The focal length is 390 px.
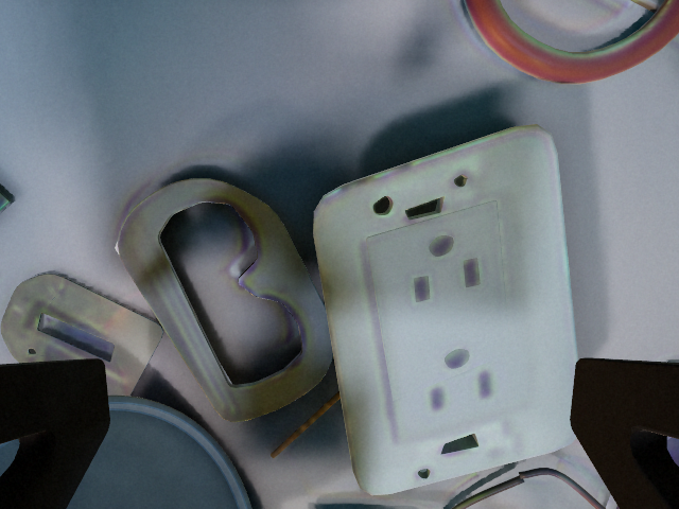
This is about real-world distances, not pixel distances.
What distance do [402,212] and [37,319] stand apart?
0.145 meters

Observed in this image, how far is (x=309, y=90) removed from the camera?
14.0 centimetres

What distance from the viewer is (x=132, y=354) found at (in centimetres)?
15.3

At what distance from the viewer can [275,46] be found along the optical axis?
0.137 metres

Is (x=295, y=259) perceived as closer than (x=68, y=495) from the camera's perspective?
No

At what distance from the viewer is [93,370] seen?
0.069 m

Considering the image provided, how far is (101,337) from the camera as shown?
0.151 metres

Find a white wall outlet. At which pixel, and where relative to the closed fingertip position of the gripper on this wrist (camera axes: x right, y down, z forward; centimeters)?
(432, 405), offset (3.1, 2.5, 5.8)

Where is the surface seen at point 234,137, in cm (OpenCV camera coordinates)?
(-3.8, -4.3, 14.2)

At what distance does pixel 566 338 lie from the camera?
13.2 centimetres

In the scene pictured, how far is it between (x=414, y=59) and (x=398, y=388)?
0.114 metres

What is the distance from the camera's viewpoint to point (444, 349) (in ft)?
0.429

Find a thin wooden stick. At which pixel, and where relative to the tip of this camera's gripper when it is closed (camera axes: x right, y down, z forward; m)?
(307,425), offset (-0.013, 0.043, 0.084)

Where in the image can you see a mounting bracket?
(132, 334)

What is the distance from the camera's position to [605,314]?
157 millimetres

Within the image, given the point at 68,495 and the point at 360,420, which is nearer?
the point at 68,495

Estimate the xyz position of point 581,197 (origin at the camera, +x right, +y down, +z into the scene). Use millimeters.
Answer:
(90, -21, 149)

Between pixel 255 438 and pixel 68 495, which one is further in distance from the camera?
pixel 255 438

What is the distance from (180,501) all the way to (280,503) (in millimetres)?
48

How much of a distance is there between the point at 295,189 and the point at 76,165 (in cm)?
8.1
